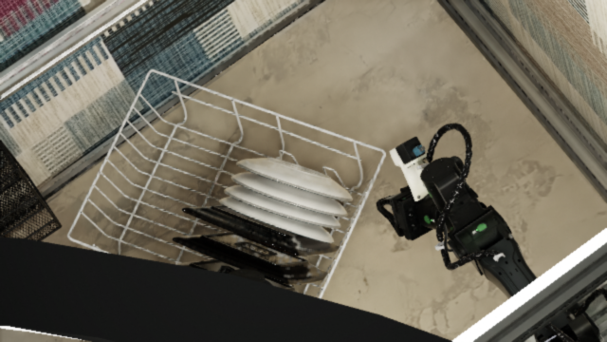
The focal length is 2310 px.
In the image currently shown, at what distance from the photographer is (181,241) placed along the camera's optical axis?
12.019 feet

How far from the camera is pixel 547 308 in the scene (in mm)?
2757

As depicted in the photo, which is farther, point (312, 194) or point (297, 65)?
point (297, 65)

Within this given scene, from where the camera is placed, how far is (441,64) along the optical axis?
3.942 m

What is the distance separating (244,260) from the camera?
3.643 m

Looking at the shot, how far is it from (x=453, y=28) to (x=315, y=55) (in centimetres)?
24.4

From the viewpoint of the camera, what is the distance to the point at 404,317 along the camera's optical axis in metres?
3.776

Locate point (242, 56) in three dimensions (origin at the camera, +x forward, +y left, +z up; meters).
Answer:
(4.060, 0.108, 0.201)

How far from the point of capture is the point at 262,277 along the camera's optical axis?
3.433m

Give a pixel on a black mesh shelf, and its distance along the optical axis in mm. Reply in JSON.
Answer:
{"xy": [9, 159], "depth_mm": 3602}

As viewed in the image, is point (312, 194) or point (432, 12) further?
point (432, 12)

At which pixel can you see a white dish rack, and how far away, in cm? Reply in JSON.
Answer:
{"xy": [176, 261], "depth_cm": 386.0}

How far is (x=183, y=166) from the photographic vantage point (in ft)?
12.980

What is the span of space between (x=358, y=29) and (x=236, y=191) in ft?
1.398

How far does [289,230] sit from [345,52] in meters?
0.432

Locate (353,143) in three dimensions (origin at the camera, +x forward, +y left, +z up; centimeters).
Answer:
(378.6, -8.2, 4.4)

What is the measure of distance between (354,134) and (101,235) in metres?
0.463

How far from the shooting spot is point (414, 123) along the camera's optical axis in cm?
390.7
